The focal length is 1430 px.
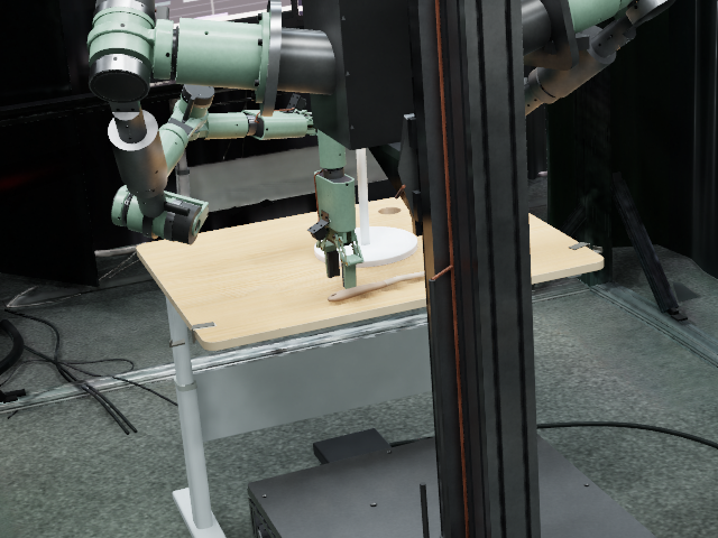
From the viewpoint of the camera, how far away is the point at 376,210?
3.130 meters

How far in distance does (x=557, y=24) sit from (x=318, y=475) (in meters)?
0.902

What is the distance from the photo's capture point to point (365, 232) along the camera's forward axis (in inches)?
113.19

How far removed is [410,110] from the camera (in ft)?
6.722

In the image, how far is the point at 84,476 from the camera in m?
3.367

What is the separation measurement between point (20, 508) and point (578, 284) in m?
1.793

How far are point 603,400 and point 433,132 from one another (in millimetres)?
1762

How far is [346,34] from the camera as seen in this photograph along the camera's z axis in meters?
1.980

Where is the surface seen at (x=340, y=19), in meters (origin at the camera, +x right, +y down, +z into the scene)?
(-0.025, -0.343, 1.970)

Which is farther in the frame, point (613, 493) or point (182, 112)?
point (613, 493)

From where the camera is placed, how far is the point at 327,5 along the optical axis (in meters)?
2.011

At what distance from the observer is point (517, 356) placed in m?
1.996

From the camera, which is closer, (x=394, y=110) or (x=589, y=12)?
(x=394, y=110)

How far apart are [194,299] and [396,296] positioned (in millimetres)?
383

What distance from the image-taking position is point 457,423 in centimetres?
209.0

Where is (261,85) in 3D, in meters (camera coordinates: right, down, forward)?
(-0.136, -0.257, 2.009)

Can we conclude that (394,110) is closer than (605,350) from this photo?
Yes
